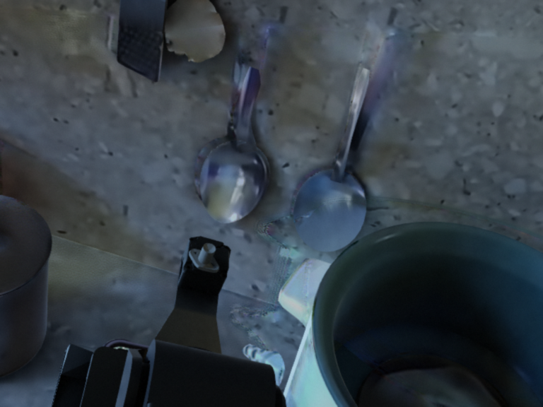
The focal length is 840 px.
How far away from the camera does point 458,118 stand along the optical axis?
676mm

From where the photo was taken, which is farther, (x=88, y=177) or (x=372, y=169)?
(x=88, y=177)

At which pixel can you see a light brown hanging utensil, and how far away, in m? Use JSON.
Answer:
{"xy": [184, 19], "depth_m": 0.664}

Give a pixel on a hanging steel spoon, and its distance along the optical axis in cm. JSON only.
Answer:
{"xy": [237, 166], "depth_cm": 76.1}

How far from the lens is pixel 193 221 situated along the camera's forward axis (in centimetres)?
82.5

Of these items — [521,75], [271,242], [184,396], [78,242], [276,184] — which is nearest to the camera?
[184,396]

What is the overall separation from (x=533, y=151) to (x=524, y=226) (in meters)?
0.081

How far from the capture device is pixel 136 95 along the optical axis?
29.17 inches

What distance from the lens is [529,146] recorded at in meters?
0.677

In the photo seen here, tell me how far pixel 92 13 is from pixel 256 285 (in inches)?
12.67

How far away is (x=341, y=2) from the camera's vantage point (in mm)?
636

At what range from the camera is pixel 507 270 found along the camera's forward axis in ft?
2.319

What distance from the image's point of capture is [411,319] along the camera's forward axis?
0.762 meters

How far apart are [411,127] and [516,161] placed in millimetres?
90

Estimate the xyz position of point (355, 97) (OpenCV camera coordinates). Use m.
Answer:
(0.068, -0.087, 0.686)

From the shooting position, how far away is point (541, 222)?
2.371ft

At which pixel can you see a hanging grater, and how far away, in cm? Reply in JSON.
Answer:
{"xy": [140, 32], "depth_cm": 67.6}

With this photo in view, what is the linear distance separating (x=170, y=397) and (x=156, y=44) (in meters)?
0.379

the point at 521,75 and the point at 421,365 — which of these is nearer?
the point at 521,75

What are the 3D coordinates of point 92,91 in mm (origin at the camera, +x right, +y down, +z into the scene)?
(-159, -100, 750)
